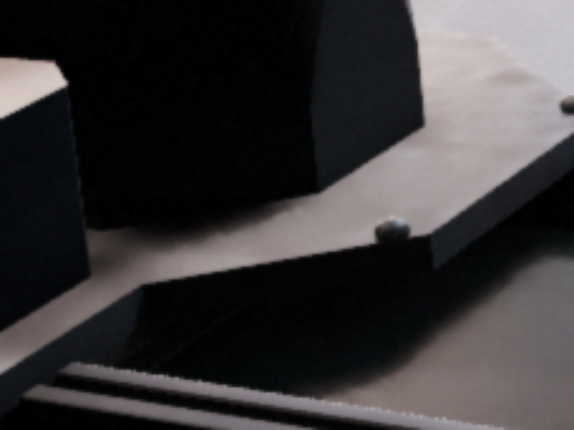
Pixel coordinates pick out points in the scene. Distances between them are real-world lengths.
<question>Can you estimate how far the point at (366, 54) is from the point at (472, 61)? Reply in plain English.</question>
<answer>Straight-line distance, the point at (472, 61) to the point at (366, 54): 8.3 centimeters.</answer>
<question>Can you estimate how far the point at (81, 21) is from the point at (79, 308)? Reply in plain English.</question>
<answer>Straight-line distance, the point at (79, 308) to the point at (81, 21): 7.2 centimeters.</answer>
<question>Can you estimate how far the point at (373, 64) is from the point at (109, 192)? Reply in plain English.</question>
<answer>Straight-line distance, the point at (109, 192) to the point at (373, 64): 7.5 centimeters.</answer>
